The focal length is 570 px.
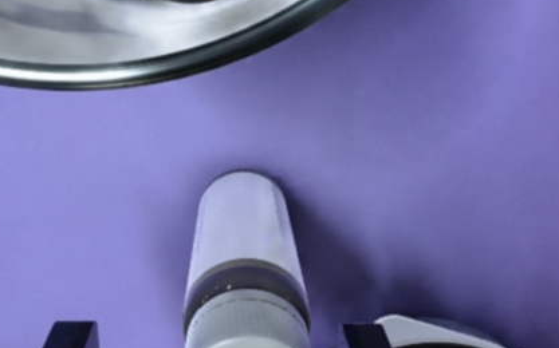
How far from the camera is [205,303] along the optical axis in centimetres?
10.0

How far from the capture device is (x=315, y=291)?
6.81 inches

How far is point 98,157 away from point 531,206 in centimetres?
12.4

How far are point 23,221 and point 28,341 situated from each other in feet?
0.134

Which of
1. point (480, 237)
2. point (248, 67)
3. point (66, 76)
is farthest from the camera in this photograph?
point (480, 237)

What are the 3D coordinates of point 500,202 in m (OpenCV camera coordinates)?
(0.063, 0.008, 0.168)

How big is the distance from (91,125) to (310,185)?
0.206 feet

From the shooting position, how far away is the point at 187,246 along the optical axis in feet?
0.541

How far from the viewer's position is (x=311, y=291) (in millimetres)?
173

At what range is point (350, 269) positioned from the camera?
0.172 metres

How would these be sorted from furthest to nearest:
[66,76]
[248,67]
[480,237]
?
1. [480,237]
2. [248,67]
3. [66,76]

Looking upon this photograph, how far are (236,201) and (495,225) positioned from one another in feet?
0.270

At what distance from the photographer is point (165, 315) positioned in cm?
17.2

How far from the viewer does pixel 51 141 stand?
0.496 feet

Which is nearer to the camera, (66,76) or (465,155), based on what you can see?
(66,76)

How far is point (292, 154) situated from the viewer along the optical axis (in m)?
0.158

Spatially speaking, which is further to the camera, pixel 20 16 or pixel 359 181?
pixel 359 181

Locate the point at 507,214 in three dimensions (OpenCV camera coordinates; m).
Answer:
(0.065, 0.012, 0.169)

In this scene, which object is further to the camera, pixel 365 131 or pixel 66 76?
pixel 365 131

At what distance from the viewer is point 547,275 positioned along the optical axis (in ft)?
0.581

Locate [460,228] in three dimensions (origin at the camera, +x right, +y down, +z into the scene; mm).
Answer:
(52, 16, 170)
